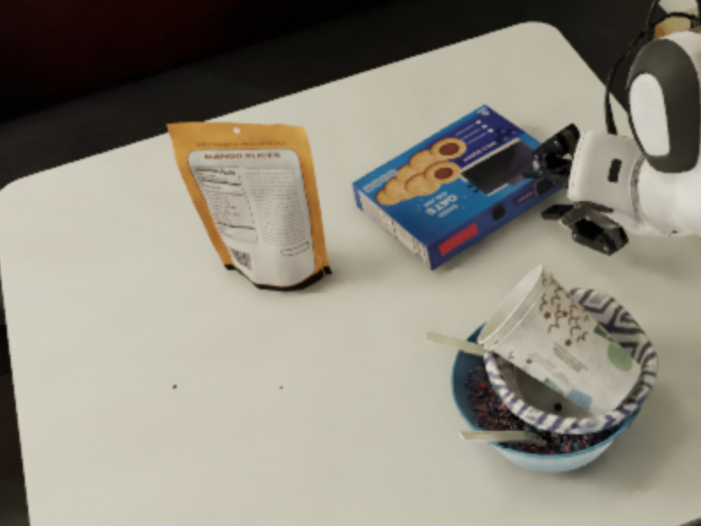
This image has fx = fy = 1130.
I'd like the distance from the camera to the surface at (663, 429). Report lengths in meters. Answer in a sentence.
The distance between the camera and the surface at (663, 429) comes out to 1.040 m.

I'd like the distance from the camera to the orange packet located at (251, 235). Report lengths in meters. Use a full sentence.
The distance between the camera and the orange packet located at (251, 235) comes out to 1.204 m.

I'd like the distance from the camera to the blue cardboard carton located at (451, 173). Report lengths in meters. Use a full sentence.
The distance between the camera and the blue cardboard carton located at (451, 173) comes out to 1.268 m.

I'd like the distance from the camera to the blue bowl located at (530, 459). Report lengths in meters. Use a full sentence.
The distance between the camera and the blue bowl located at (530, 459) comes out to 0.979 m.

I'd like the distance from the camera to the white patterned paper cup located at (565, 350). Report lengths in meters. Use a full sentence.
The distance between the camera and the white patterned paper cup located at (565, 350) comes out to 0.956 m.

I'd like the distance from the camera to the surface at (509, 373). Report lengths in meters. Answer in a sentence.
The distance between the camera and the surface at (509, 373) comes out to 1.027 m.

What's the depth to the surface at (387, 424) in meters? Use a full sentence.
Looking through the camera, the surface at (387, 424) is about 1.094 m away.

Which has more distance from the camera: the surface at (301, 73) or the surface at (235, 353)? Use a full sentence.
Given the surface at (235, 353) and the surface at (301, 73), the farther one from the lens is the surface at (301, 73).

